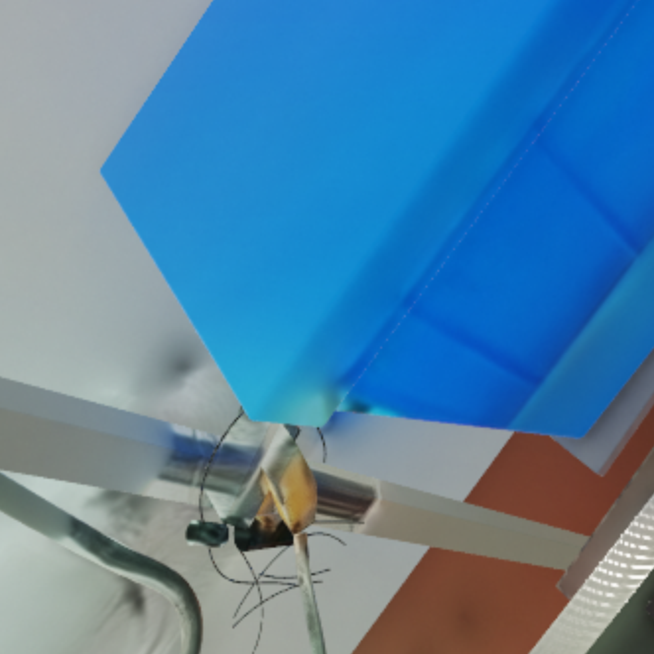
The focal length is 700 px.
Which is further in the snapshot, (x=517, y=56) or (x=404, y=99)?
(x=404, y=99)

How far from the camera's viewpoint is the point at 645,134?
0.426 metres

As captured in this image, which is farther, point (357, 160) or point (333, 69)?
point (333, 69)

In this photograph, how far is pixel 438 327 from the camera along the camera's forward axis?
0.432 meters

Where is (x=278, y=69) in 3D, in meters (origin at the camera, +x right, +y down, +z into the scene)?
(-0.033, -0.184, 0.499)

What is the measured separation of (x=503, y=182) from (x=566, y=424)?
0.268m

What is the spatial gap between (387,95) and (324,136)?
0.166 feet

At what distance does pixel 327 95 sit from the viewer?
1.452ft

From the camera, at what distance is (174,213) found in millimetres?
531

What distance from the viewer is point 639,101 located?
408mm

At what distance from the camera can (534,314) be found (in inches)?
18.48

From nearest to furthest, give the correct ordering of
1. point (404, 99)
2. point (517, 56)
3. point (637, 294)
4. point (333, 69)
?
point (517, 56) < point (404, 99) < point (333, 69) < point (637, 294)

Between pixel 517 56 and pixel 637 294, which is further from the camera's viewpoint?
pixel 637 294

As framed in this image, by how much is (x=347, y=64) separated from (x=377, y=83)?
41 millimetres

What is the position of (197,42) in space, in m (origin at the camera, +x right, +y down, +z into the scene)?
(-0.110, -0.248, 0.615)

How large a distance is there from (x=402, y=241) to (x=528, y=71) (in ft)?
0.358

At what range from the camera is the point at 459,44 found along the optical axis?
0.369 meters

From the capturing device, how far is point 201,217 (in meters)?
0.500

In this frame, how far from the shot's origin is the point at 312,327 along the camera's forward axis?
0.375 meters

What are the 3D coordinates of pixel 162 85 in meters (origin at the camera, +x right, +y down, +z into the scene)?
(-0.144, -0.215, 0.635)

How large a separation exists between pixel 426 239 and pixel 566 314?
16.8 cm

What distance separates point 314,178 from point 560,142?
14.9cm

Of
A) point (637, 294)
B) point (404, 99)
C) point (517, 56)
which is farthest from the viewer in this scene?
point (637, 294)
